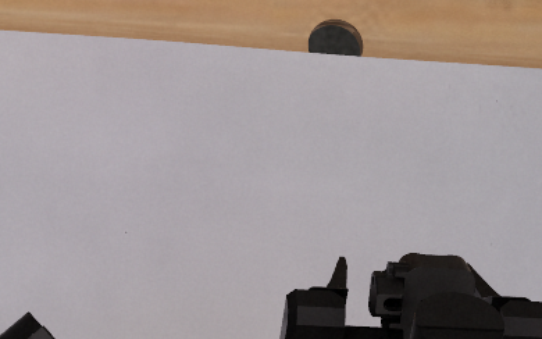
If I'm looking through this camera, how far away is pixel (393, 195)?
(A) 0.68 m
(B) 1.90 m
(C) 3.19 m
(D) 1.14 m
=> B
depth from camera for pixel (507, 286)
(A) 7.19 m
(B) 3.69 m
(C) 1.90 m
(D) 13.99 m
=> C
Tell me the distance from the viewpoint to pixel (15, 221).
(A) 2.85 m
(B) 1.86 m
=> B
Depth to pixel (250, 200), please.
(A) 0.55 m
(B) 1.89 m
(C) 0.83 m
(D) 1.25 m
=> B
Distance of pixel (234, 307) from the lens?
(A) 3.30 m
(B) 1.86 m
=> B
